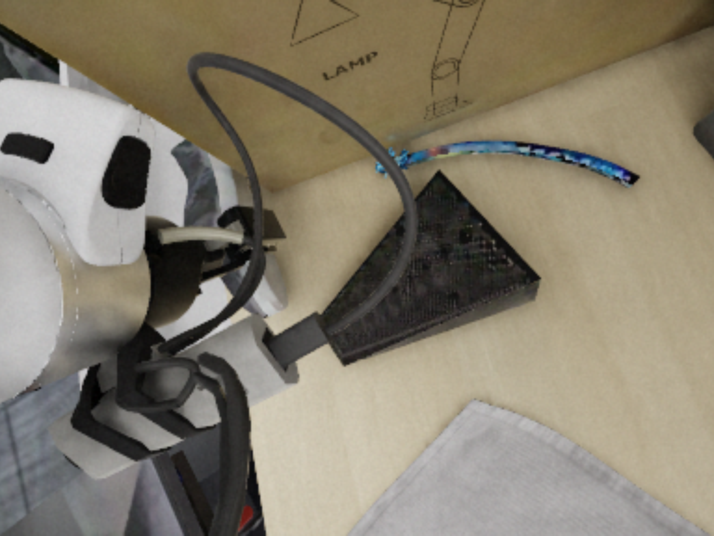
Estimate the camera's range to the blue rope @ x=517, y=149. 0.340 metres
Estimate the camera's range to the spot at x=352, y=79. 0.251 metres
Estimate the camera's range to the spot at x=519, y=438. 0.309 metres
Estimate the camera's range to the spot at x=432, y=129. 0.365 metres
